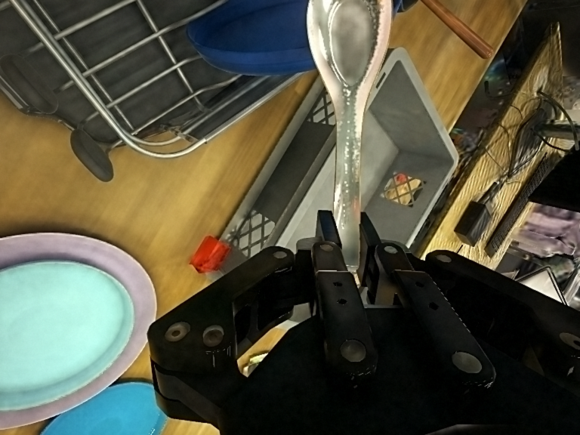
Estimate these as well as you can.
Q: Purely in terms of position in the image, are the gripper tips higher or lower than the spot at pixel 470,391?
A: higher
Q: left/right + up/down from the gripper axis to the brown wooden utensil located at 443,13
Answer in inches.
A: right: 5.4 in; up: 5.0 in
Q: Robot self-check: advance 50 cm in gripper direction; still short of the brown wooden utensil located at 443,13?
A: no
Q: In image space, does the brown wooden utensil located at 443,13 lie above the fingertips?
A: yes
